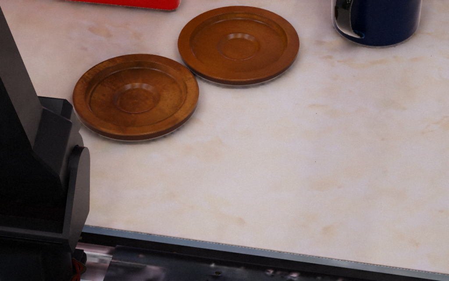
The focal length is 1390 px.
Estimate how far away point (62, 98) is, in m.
1.251
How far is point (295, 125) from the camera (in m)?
1.217
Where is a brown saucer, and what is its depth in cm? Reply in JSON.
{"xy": [231, 34], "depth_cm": 130.7}
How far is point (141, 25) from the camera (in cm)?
133.0
